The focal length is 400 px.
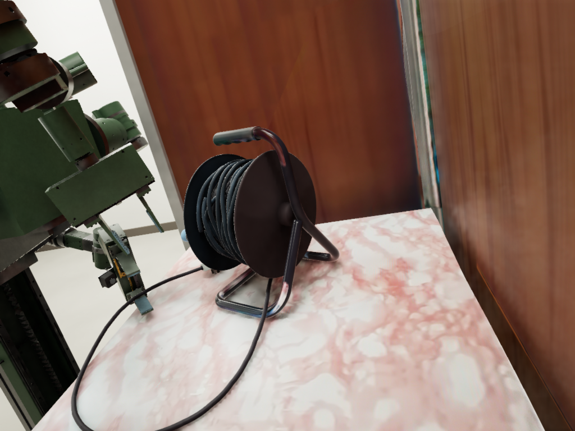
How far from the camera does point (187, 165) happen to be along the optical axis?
114.0 cm

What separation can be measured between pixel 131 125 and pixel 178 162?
15.7 cm

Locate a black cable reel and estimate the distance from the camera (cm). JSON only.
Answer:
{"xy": [272, 244], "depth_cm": 70.2}

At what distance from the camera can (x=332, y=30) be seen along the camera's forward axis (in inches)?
37.61

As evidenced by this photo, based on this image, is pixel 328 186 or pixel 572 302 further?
pixel 328 186

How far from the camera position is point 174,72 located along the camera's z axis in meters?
1.05

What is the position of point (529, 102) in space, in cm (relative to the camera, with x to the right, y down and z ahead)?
(23.7, -11.0, 39.5)

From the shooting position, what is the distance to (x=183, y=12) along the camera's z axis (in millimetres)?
991

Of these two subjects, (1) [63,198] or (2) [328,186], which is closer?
(1) [63,198]

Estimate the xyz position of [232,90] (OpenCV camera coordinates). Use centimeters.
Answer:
(-14.2, -32.3, 104.3)

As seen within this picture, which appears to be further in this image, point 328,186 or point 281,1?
point 328,186

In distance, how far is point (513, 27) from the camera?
1.299ft

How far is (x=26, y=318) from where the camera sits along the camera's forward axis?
0.97 metres

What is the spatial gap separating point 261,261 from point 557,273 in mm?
424

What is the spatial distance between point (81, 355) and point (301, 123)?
6.024ft

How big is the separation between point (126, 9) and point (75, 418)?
0.92 metres

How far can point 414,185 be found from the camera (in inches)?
41.88

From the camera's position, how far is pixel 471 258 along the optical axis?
2.546ft
